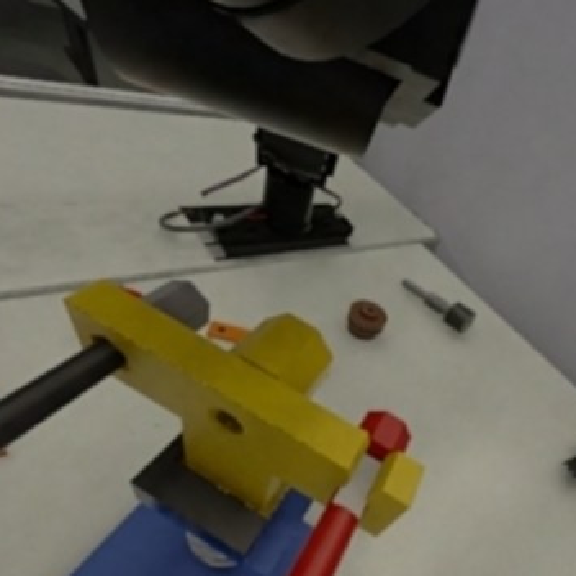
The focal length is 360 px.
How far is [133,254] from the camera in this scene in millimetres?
443

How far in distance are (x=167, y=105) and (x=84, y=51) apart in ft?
3.091

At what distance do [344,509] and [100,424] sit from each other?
0.249 meters

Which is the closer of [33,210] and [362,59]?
[362,59]

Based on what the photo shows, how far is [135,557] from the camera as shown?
0.667 feet

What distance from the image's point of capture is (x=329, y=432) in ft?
0.349

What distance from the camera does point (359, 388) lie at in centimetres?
34.6

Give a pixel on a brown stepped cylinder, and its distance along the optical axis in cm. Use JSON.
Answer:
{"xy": [367, 315], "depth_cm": 39.3}

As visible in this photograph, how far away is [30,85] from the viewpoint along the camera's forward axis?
2.487 ft

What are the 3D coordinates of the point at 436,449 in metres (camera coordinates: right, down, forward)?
(0.145, 0.158, 0.297)

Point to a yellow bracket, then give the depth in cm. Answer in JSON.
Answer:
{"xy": [270, 439], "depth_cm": 11.2}

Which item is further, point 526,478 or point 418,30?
point 526,478

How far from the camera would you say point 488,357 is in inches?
16.38

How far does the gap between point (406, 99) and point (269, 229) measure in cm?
40.2

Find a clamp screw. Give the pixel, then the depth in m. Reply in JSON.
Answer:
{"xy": [460, 311], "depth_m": 0.430}

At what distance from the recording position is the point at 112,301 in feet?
0.459

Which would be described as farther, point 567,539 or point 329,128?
point 567,539

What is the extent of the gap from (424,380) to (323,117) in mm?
335

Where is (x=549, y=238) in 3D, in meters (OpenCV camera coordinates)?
(0.368, -0.061, 0.474)

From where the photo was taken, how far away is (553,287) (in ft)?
1.530
